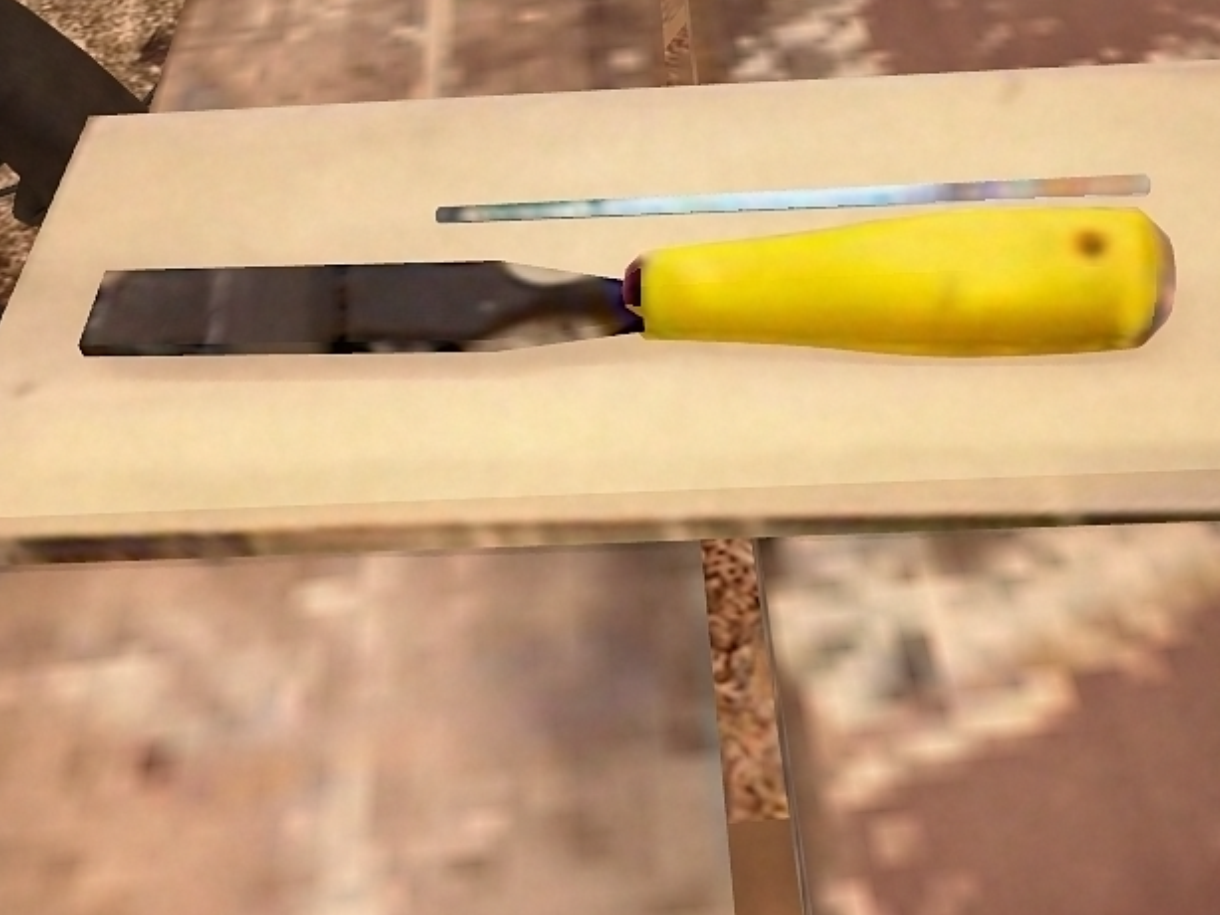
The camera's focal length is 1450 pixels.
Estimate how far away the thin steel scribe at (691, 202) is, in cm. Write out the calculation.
Real size ≈ 19.1 cm
Opposite edges: (436, 213), (1149, 184)
Apparent size = sqrt((1149 - 436)^2 + (213 - 184)^2) = 714 px
Depth = focal length * real size / apparent size = 1450 * 19.1 / 714 = 38.8 cm
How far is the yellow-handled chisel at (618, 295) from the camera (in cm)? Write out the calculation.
Real size ≈ 26.1 cm
Opposite edges: (89, 314), (1175, 276)
Apparent size = sqrt((1175 - 89)^2 + (314 - 276)^2) = 1087 px
Depth = focal length * real size / apparent size = 1450 * 26.1 / 1087 = 34.8 cm
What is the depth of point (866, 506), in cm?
32.9
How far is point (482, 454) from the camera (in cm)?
34.0
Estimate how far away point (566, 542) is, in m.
0.342
